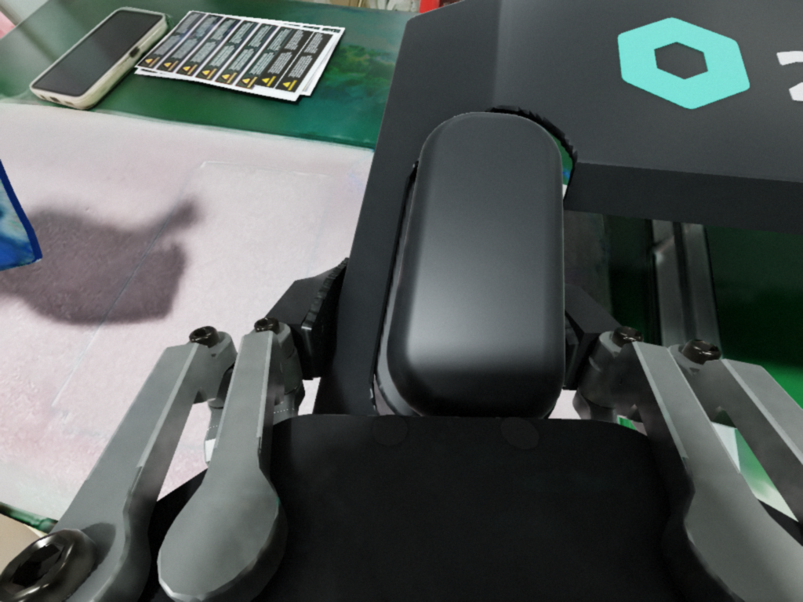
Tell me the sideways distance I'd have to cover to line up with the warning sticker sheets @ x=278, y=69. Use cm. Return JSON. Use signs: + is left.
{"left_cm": 17}
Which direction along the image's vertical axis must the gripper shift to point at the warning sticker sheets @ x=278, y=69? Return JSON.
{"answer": "up"}
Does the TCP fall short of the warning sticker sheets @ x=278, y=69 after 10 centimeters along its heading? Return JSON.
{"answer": true}
